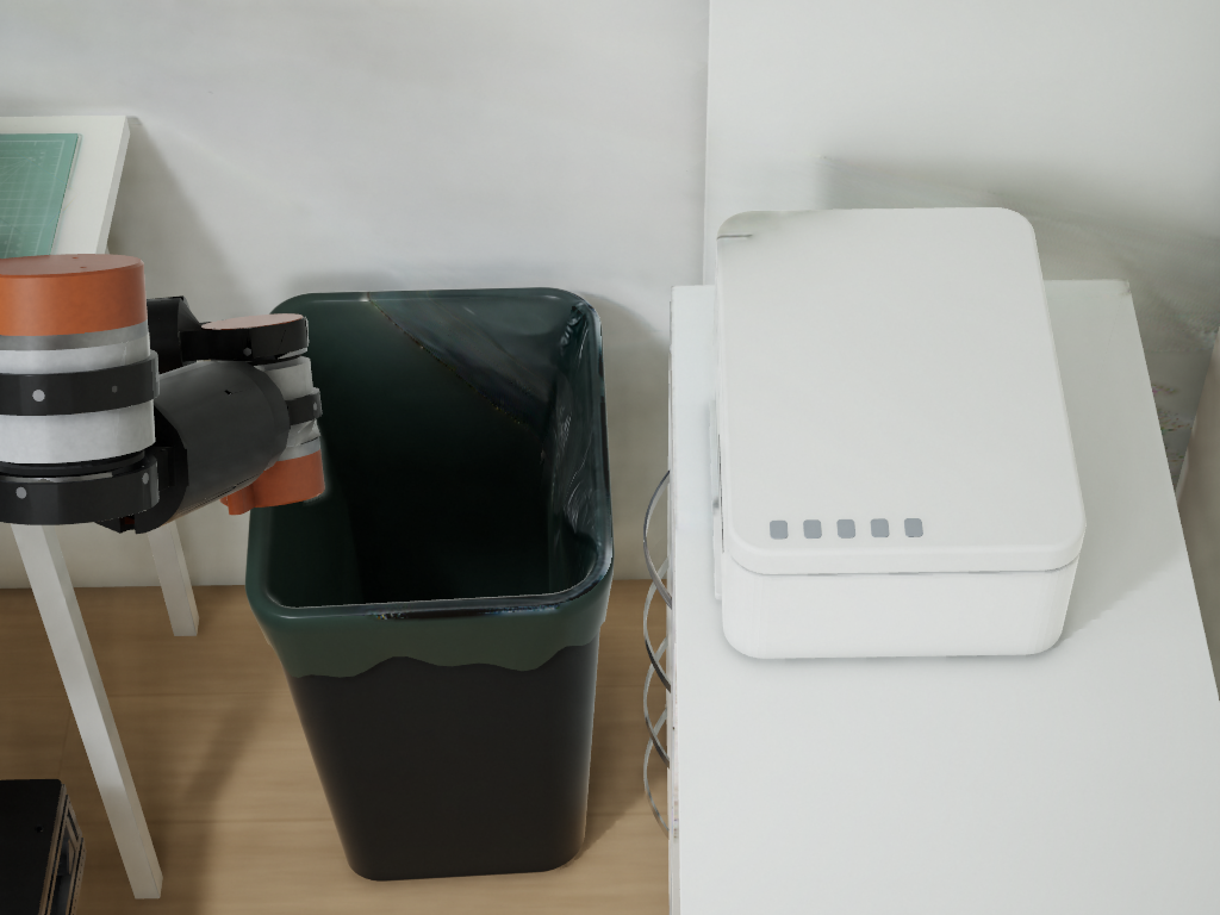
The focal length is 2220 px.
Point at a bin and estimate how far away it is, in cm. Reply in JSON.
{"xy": [499, 500], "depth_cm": 262.7}
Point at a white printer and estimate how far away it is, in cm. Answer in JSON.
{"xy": [906, 341], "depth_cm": 199.1}
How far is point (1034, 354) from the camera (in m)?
1.98
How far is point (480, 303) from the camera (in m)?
2.47
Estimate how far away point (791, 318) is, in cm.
201.2
